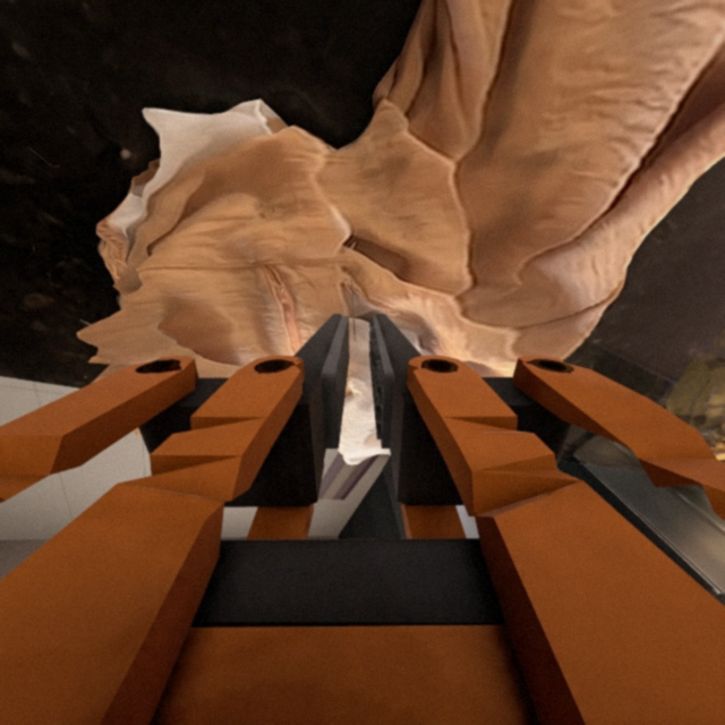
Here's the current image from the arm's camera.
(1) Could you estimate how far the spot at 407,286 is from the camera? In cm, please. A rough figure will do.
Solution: The distance from the camera to the spot at 407,286 is 12 centimetres.
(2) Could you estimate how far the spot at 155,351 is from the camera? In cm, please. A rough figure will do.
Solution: The distance from the camera to the spot at 155,351 is 12 centimetres.
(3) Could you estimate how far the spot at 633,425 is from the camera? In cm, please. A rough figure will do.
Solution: The distance from the camera to the spot at 633,425 is 3 centimetres.
